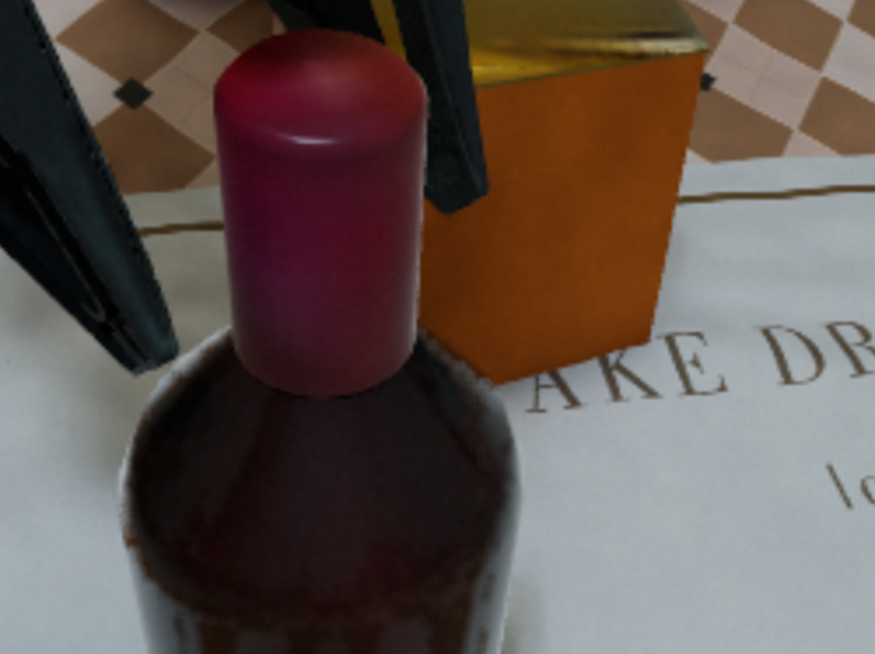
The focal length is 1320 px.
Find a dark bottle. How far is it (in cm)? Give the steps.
Pixel: (390, 564)
Edge pixels: (136, 615), (506, 601)
Apparent span = sqrt((506 - 136)^2 + (615 - 601)^2) = 370 px
Real span: about 7.1 cm
Distance from the camera = focal length * real span / apparent span = 1320 * 7.1 / 370 = 25.3 cm
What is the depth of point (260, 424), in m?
0.225
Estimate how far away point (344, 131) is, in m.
0.188
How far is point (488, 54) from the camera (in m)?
0.364
